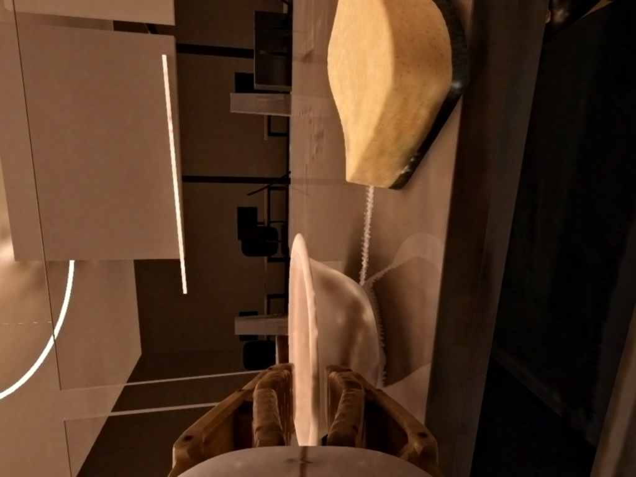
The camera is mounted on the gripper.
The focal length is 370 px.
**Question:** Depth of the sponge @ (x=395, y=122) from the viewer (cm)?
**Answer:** approx. 15.2 cm

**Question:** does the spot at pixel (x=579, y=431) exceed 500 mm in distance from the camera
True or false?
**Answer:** false

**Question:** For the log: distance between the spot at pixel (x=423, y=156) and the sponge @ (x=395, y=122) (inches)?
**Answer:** approx. 1.0 in

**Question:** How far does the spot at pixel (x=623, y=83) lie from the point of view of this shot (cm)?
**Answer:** approx. 31.0 cm

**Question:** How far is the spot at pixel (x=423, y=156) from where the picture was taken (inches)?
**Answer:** approx. 6.7 in

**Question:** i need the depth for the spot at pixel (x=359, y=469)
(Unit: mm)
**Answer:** approx. 71 mm

